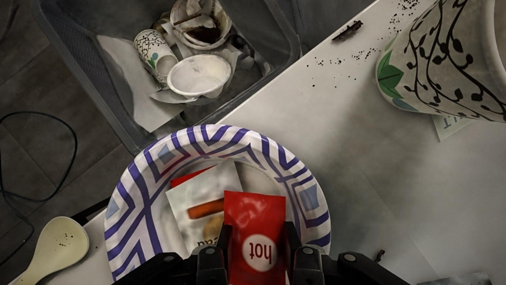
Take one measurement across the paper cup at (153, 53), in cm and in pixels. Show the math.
Real size ≈ 7.4 cm
Edge pixels: (145, 62), (165, 42)
Size in pixels = √((165 − 145)² + (62 − 42)²) = 28 px
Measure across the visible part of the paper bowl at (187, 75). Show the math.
Real size ≈ 15.3 cm
Edge pixels: (167, 77), (230, 75)
Size in pixels = √((230 − 167)² + (77 − 75)²) = 63 px
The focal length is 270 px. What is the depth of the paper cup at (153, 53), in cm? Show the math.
Distance = focal length × real size / size in pixels = 270 × 7.4 / 28 = 71.4 cm
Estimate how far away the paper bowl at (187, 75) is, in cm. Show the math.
Distance = focal length × real size / size in pixels = 270 × 15.3 / 63 = 65.6 cm
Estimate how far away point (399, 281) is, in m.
0.106
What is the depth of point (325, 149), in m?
0.207
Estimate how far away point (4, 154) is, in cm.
108.5
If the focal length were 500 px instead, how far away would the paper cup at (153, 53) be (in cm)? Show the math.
Distance = focal length × real size / size in pixels = 500 × 7.4 / 28 = 132.1 cm
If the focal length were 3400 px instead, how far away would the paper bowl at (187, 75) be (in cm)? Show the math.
Distance = focal length × real size / size in pixels = 3400 × 15.3 / 63 = 825.7 cm
